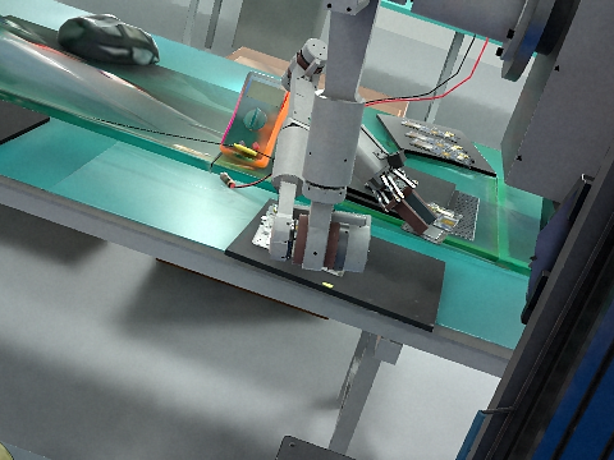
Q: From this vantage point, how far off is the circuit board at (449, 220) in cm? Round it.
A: Approximately 138 centimeters.
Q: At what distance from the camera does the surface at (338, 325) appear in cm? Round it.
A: Approximately 259 centimeters.
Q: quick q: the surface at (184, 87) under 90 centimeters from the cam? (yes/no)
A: No.
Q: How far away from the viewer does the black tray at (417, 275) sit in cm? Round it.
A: Approximately 135 centimeters.
